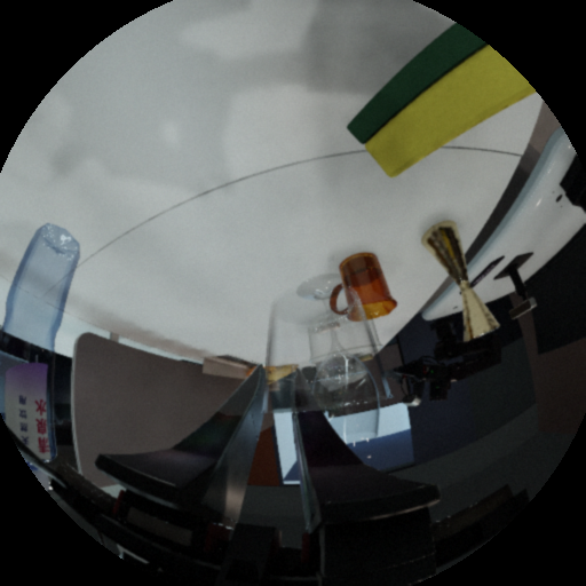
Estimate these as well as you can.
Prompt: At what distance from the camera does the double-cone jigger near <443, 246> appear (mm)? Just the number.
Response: 191

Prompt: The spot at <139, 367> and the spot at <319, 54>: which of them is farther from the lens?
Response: spot at <139, 367>

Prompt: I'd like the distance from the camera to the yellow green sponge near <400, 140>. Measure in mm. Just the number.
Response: 50

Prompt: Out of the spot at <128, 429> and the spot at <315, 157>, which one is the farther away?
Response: spot at <128, 429>

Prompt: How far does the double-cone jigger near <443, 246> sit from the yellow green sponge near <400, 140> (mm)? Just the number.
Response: 190

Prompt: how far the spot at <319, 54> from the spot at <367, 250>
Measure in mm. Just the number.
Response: 196

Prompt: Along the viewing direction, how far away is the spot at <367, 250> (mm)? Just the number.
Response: 230

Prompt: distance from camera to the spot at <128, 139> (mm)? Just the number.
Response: 82

